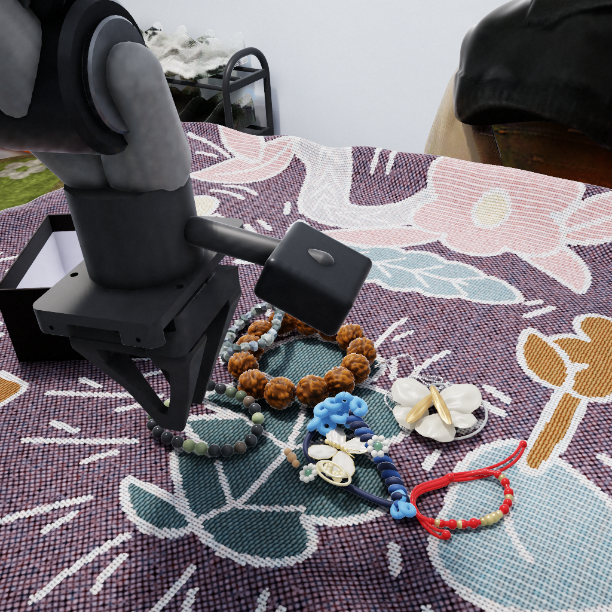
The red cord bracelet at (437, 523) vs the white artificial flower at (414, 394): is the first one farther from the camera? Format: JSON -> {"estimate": false}
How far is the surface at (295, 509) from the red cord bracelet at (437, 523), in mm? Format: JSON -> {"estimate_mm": 77}
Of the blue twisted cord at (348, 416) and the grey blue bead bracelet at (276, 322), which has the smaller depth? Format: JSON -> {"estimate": "blue twisted cord"}
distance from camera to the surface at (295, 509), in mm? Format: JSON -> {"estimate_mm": 378}
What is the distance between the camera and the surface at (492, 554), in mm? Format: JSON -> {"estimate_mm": 348}
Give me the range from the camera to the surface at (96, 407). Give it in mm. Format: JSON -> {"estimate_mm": 454}
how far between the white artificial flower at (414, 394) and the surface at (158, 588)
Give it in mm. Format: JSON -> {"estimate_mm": 188}
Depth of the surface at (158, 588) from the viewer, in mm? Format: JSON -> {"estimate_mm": 342}
